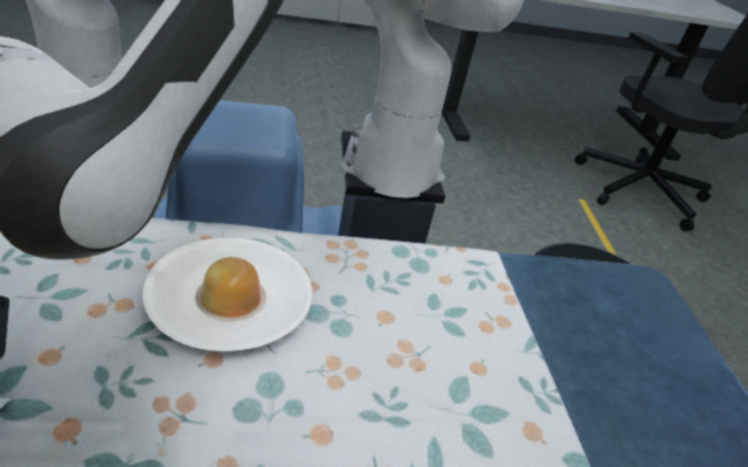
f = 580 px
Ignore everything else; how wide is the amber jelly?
0.082 m.
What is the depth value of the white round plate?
0.686 m.
